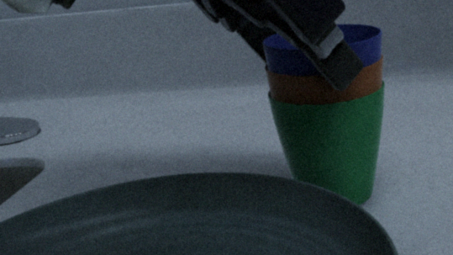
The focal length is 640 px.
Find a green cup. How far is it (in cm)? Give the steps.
Pixel: (347, 154)
Edge pixels: (283, 151), (379, 141)
Span in pixels = sqrt((379 - 283)^2 + (151 - 141)^2) = 97 px
Physical span ≈ 6.3 cm
Depth = focal length * physical span / span in pixels = 640 * 6.3 / 97 = 41.6 cm
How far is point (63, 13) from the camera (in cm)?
78.1
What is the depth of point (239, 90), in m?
0.75
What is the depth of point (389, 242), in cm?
30.5
